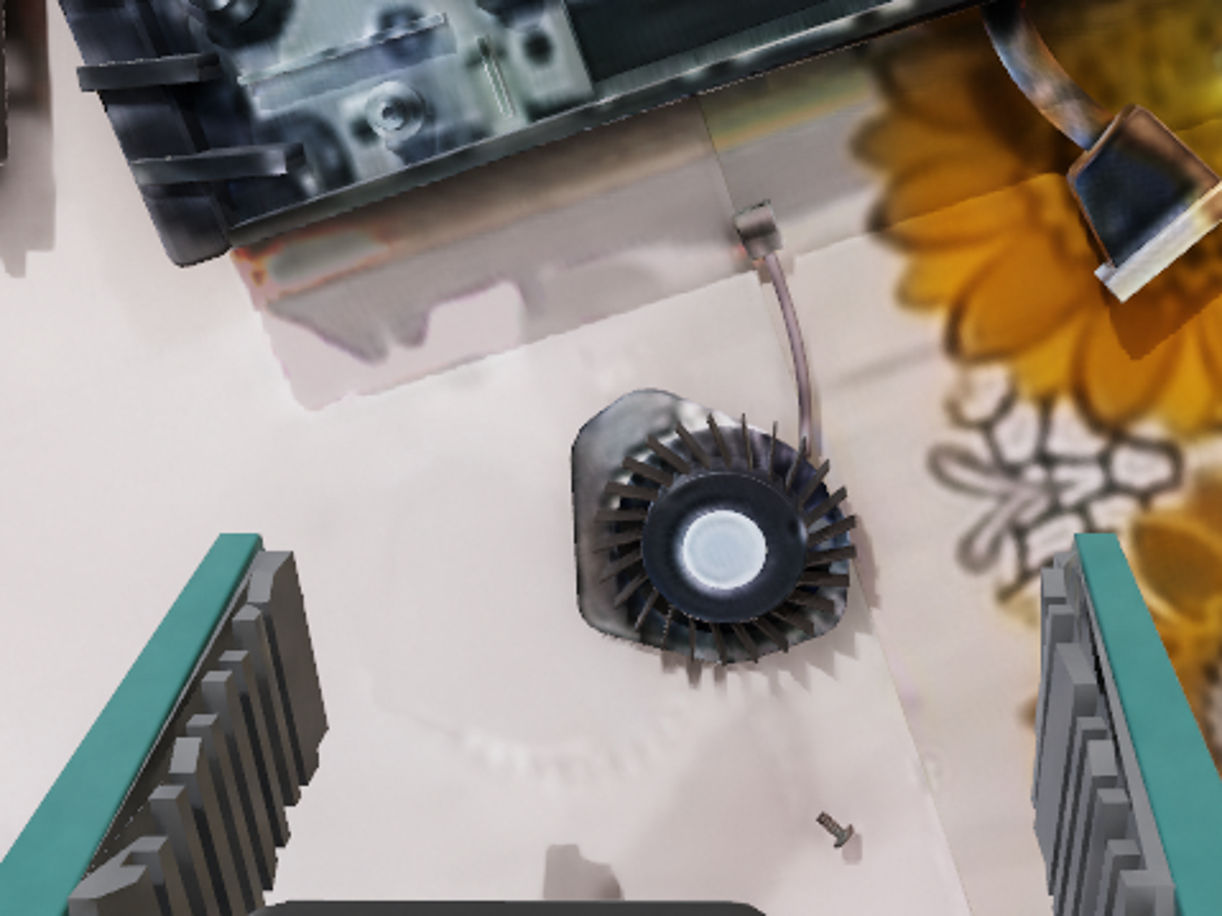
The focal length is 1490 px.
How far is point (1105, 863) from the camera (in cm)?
11.3
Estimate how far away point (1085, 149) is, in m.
0.17
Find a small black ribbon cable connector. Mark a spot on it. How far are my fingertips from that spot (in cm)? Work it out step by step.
Where the fingertips would meet: at (672, 637), depth ≈ 14.9 cm
Small black ribbon cable connector: at (1111, 184), depth ≈ 17.3 cm
Forward = object depth − fingertip depth = 17.3 − 14.9 = 2.4 cm
Right of the fingertips ≈ 4.9 cm
Down from the fingertips ≈ -4.8 cm
Total distance = √(forward² + right² + down²) = √(2.4² + 4.9² + (-4.8)²) = 7.3 cm
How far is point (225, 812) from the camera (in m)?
0.13
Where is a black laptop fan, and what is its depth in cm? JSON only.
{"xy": [654, 480], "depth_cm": 18.2}
